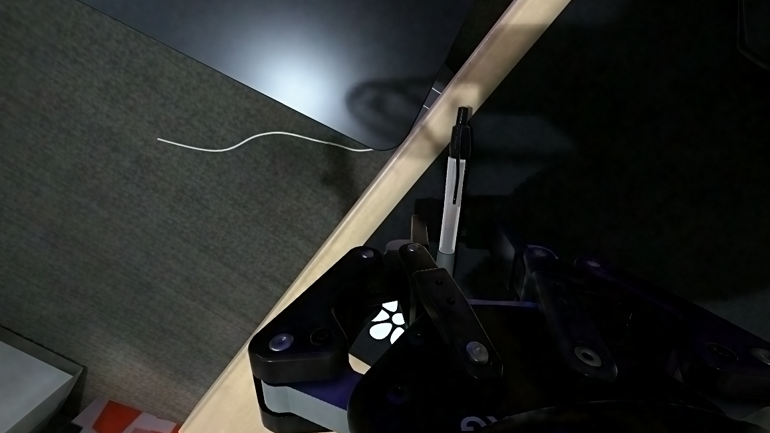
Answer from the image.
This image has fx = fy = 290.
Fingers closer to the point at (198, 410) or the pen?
The answer is the pen.
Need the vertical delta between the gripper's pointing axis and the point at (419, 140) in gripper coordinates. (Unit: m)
0.049 m up in the tool frame.
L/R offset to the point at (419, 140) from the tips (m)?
Close to 0.021 m to the left.
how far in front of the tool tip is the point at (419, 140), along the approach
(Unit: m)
That'd be 0.024 m.
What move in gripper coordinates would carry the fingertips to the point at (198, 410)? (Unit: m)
It's 0.210 m to the left, 0.185 m down and 0.023 m forward in the gripper's frame.
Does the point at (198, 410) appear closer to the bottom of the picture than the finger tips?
Yes.
